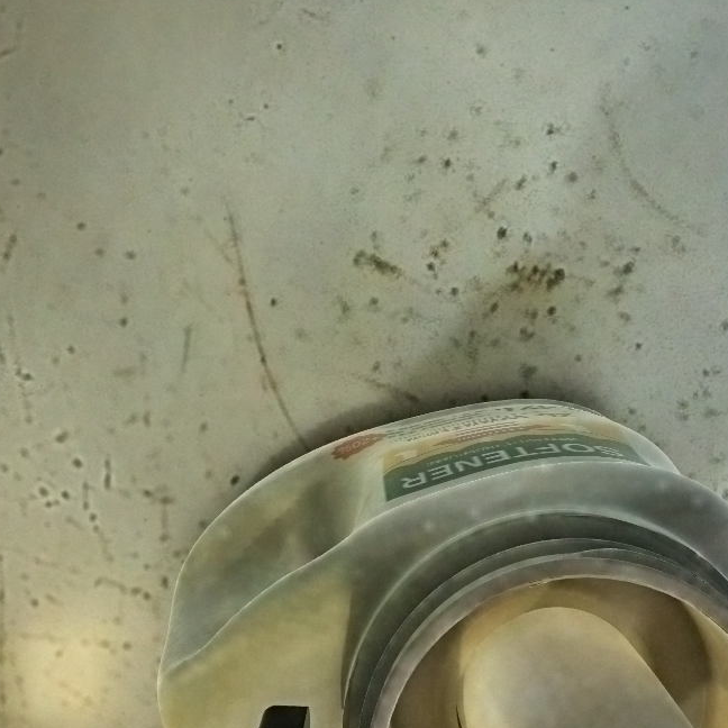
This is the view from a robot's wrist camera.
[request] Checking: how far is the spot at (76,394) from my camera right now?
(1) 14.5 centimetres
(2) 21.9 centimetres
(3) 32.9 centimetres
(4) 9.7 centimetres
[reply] (3)
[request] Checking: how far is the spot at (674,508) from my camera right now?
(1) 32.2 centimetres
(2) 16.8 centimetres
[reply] (2)
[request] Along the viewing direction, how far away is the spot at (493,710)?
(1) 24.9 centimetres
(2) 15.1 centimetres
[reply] (2)
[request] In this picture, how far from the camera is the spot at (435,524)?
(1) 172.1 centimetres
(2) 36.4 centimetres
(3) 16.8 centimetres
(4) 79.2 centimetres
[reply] (3)
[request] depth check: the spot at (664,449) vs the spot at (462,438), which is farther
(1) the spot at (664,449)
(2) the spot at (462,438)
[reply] (1)
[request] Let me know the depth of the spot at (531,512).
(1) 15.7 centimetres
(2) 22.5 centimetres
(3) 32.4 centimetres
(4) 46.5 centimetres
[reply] (1)
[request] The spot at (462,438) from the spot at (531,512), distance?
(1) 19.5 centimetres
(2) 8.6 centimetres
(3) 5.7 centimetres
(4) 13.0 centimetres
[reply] (2)
